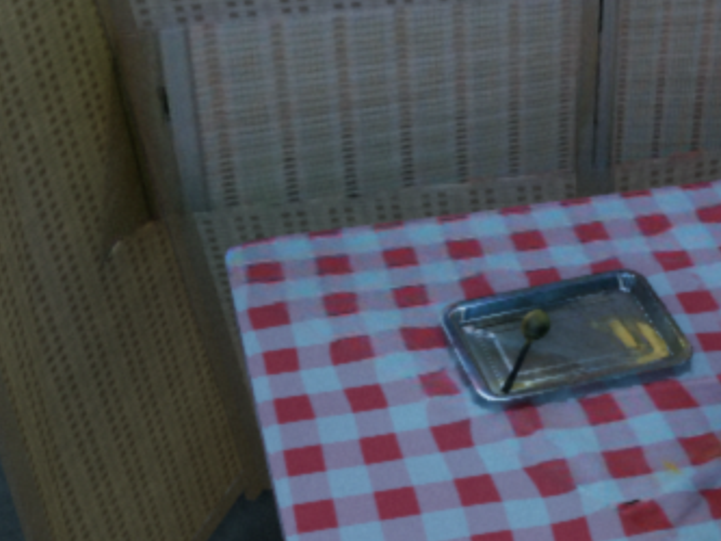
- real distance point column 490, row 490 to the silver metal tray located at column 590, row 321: 0.3 m.
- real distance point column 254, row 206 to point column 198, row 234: 0.1 m.
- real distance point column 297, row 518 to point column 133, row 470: 0.7 m.
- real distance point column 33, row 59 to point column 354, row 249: 0.5 m.
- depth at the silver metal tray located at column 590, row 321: 1.6 m.
